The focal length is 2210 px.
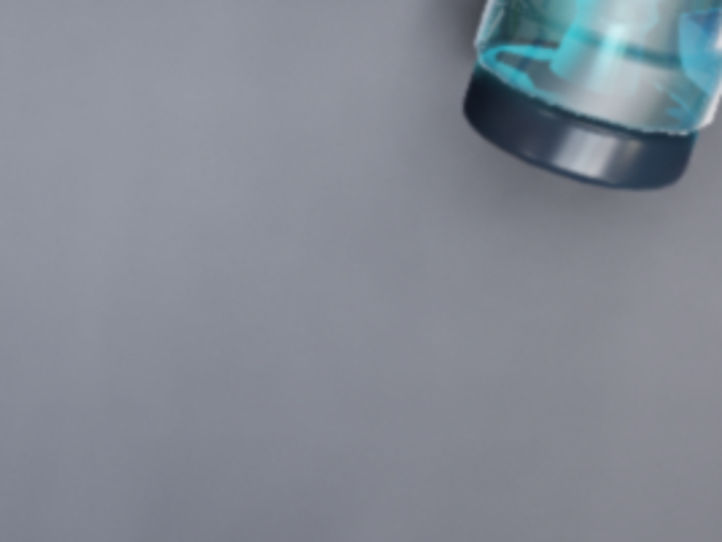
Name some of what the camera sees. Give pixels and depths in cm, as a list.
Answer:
- clear blue screwdriver (607, 47): 12.2 cm

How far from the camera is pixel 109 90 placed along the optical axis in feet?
0.452

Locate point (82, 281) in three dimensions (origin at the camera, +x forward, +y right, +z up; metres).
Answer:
(0.143, -0.018, -0.001)

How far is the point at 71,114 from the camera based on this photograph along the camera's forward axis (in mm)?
139

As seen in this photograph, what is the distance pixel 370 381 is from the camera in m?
0.147

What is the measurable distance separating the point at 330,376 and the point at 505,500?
0.050 feet

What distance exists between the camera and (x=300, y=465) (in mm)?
149

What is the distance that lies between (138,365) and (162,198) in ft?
0.040

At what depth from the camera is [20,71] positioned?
13.7cm

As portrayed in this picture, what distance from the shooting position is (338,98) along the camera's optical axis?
0.138m

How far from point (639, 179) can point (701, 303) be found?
0.072 feet

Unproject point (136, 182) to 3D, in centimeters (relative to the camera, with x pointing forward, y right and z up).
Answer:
(14.1, -1.4, 0.6)

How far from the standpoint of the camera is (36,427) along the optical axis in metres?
0.148

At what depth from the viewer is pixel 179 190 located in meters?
0.141
